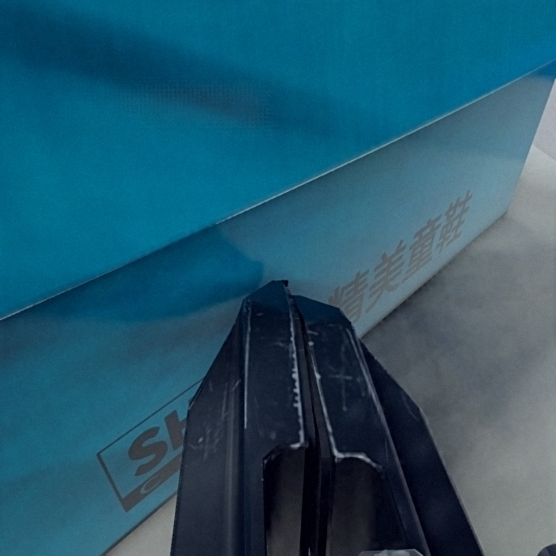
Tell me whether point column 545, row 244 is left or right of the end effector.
Right.
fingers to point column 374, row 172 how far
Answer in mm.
36 millimeters.
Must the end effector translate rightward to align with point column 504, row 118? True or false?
True.
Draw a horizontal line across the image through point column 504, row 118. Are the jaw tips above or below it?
Below.
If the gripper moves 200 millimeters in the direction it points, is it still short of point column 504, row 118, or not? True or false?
False.
